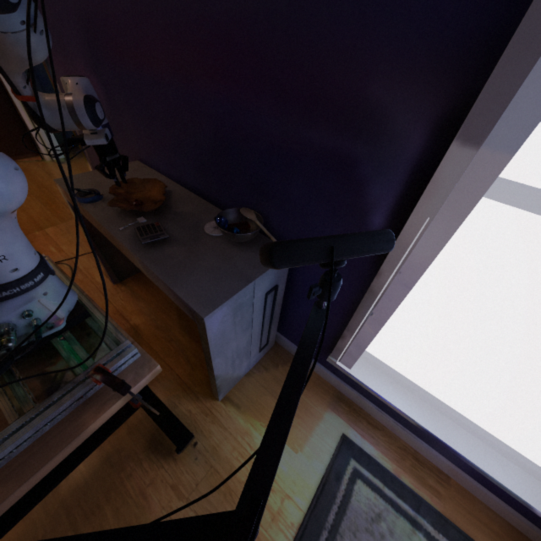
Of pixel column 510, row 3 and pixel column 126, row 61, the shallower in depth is pixel column 510, row 3.
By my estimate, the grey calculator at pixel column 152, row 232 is 95.5 cm from the camera.
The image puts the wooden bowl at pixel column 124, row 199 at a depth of 109.0 cm.
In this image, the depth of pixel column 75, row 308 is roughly 59.9 cm.
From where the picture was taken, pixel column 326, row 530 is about 94.2 cm away.
